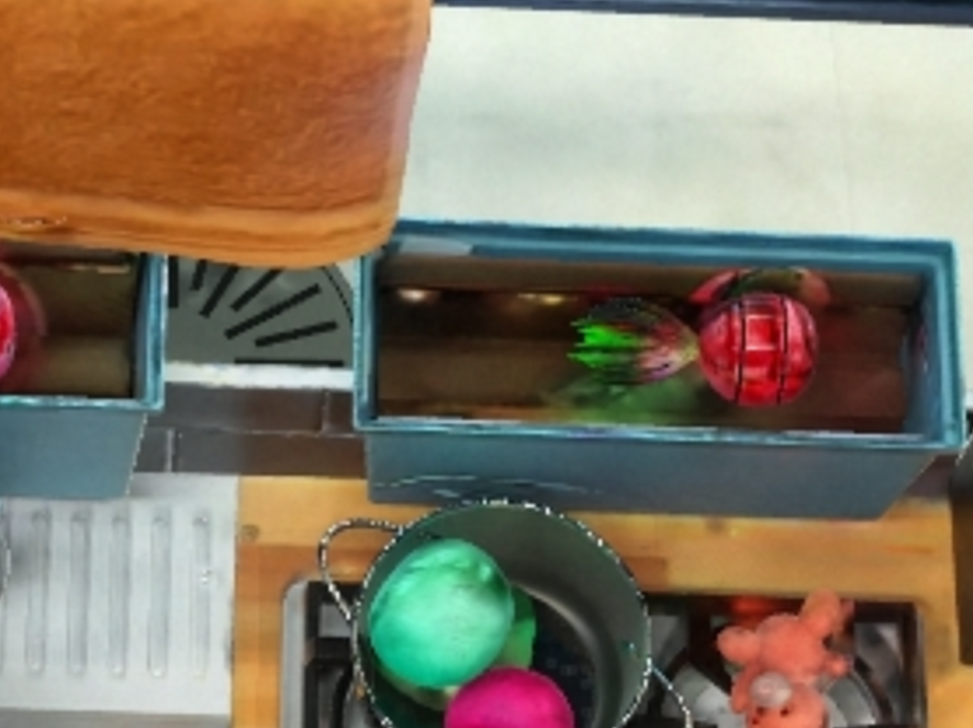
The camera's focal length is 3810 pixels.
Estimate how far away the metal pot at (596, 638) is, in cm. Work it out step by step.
Actual size: about 13.2 cm
Edge pixels: (357, 689), (642, 595)
Apparent size = sqrt((642 - 357)^2 + (689 - 595)^2) = 300 px
Distance = focal length * actual size / apparent size = 3810 * 13.2 / 300 = 167.6 cm
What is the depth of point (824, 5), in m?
1.306
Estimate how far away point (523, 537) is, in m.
1.686
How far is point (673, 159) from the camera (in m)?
2.513
